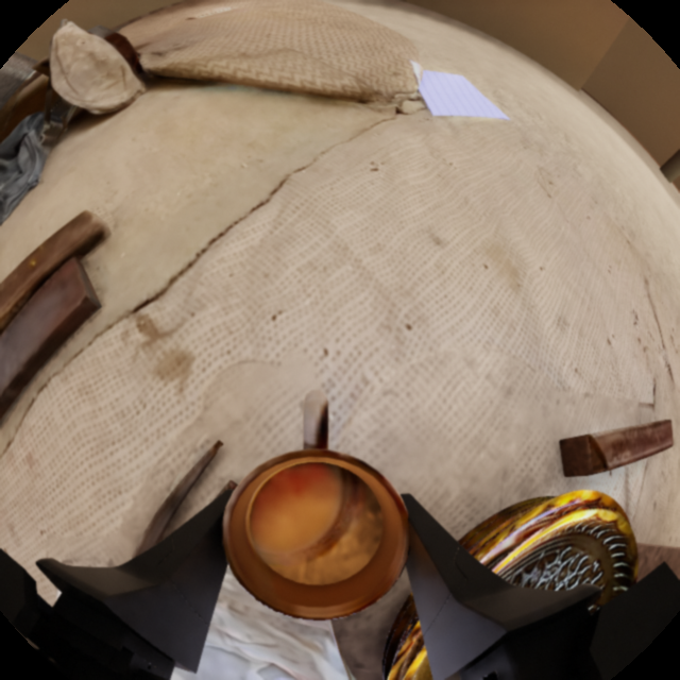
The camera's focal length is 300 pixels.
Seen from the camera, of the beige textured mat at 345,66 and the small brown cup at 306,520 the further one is the beige textured mat.
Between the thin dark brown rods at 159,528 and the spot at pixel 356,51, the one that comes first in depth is the thin dark brown rods at 159,528.
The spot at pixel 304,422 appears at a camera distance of 4 inches.
